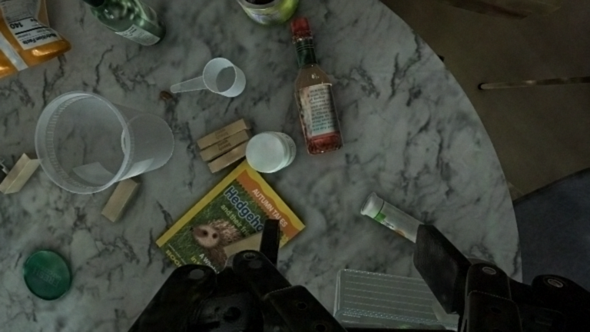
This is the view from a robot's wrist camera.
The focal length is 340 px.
Could you estimate how far the point at 131,248 is from the camera in centimeters? A rough figure will do.
54 cm
What distance is the green disc seen at 43,266 from the camera at in centimeters? A rough figure will do.
55 cm
How far does the wooden block seen at 117,200 lie from the point of view of this shot in centimeters? A rough figure will do.
52 cm
What distance is the plastic container seen at 120,138 from the camera at in centimeters? A rough figure will do.
52 cm
